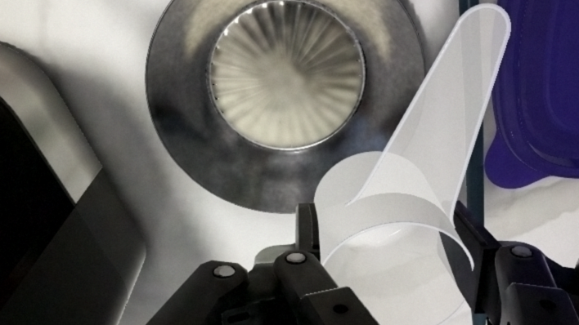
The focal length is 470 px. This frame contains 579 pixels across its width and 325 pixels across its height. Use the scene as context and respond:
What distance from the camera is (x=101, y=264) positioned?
0.24m

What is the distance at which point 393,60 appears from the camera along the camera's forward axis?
0.23 meters

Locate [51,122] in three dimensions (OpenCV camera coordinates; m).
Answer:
(-0.118, -0.020, 0.237)

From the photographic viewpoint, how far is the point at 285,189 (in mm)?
262

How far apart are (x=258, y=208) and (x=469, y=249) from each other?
5.35 inches

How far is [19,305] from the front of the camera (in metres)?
0.18

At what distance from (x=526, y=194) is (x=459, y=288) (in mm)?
168

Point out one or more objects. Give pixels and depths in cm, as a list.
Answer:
- small translucent cup [414,188]: 14.2 cm

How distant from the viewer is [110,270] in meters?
0.25

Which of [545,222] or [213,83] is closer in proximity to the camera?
[213,83]

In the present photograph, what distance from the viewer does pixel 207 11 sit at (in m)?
0.22

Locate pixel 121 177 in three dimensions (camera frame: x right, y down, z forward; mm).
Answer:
(-99, 9, 279)

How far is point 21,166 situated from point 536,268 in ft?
0.71

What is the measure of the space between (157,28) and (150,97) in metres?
0.03

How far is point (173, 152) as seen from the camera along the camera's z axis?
24.0 cm

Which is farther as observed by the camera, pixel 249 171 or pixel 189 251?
pixel 189 251

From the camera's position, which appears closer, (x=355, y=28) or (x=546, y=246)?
(x=355, y=28)

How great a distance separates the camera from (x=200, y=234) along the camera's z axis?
29.9 centimetres
